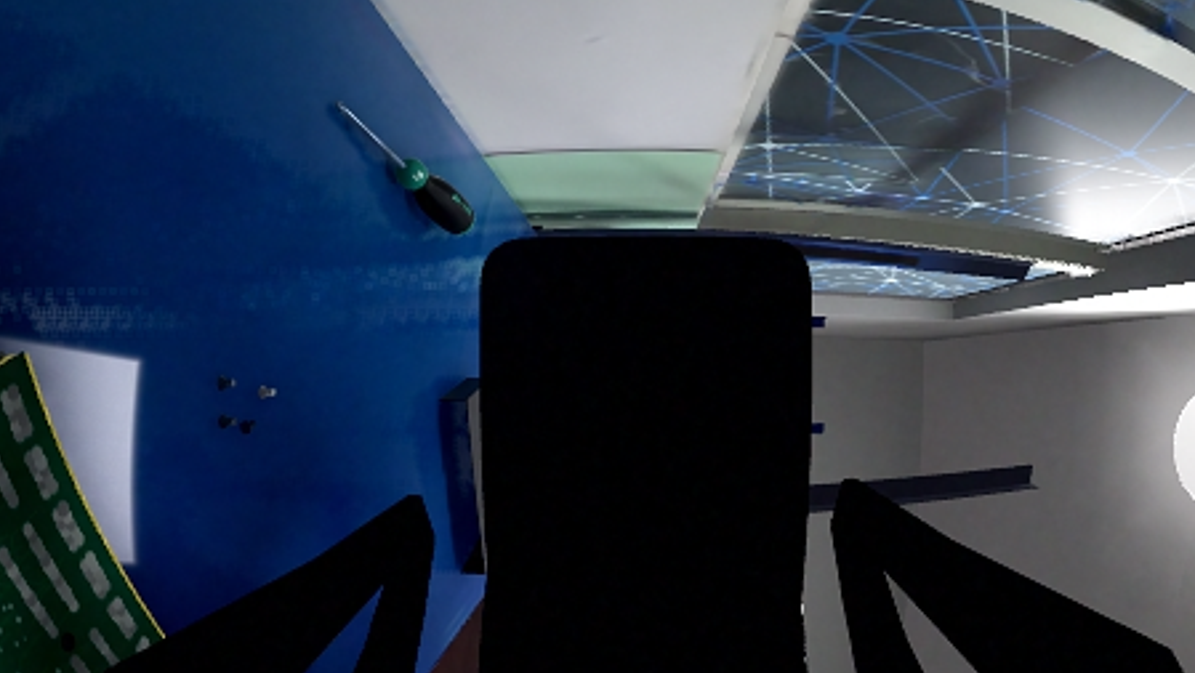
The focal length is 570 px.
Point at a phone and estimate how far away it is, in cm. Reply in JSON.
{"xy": [674, 341], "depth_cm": 12.5}
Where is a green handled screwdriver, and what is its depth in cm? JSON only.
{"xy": [440, 200], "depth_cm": 31.6}
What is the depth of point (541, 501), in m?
0.127
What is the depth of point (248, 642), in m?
0.056
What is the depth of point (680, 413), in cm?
12.6
